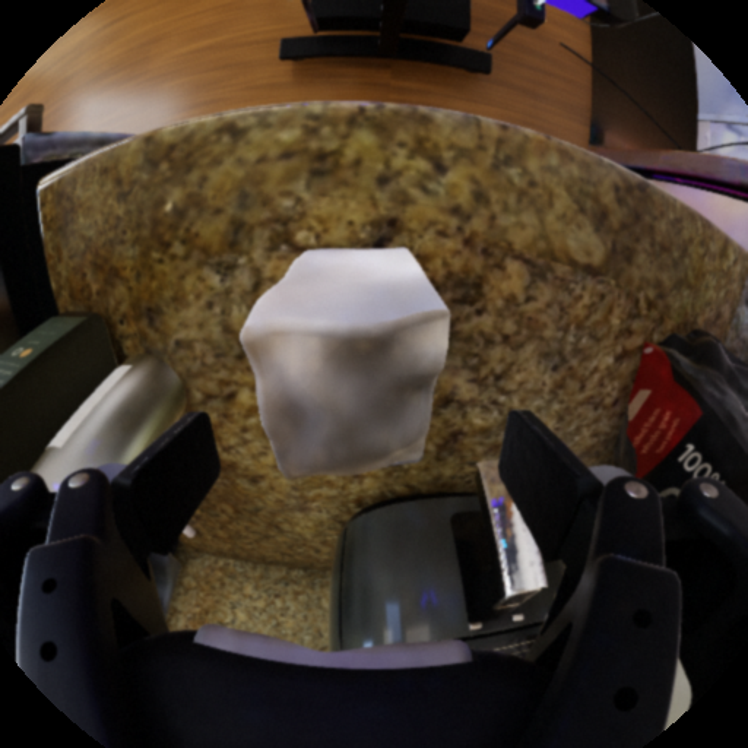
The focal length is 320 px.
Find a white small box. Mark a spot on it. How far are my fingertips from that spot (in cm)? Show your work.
Where the fingertips would meet: at (357, 423), depth ≈ 9.7 cm
White small box: at (338, 371), depth ≈ 10.4 cm
Forward = object depth - fingertip depth = 10.4 - 9.7 = 0.7 cm
Right of the fingertips ≈ -0.7 cm
Down from the fingertips ≈ -1.6 cm
Distance = sqrt(forward^2 + right^2 + down^2) = sqrt(0.7^2 + (-0.7)^2 + (-1.6)^2) = 1.9 cm
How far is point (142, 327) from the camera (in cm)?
22.1
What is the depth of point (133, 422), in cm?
18.3
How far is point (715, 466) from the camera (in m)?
0.143
